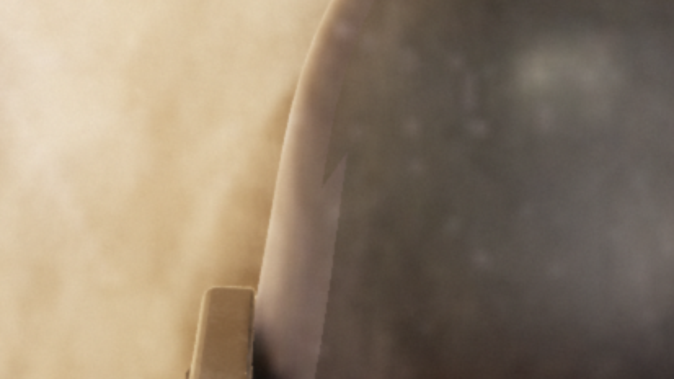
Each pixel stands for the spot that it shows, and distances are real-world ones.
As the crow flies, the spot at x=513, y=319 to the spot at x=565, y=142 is 0.019 m.
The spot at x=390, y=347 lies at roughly 0.128 m from the camera.
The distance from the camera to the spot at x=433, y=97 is 0.128 m.
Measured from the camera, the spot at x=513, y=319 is 0.126 m away.
